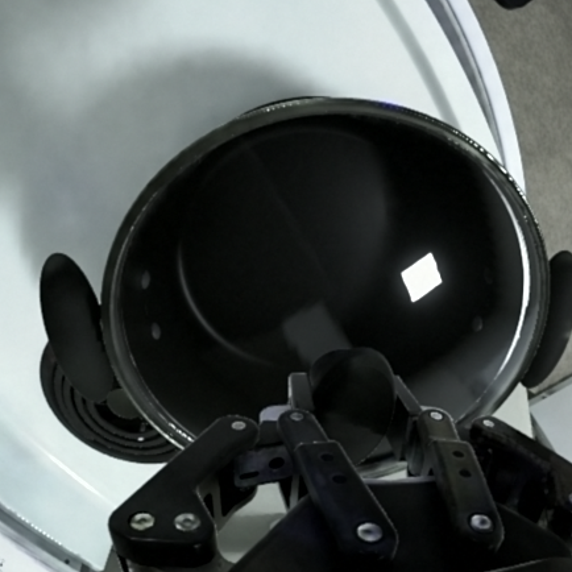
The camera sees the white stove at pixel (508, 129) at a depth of 0.324 metres.
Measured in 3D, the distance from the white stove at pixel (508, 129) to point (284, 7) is 0.229 metres.
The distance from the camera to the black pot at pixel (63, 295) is 0.189 metres.
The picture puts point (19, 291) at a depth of 0.308 metres.
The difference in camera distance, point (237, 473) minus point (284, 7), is -0.126 metres.
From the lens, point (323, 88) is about 0.261 metres away.
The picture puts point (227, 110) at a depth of 0.264 metres.
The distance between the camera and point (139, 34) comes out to 0.236 metres.
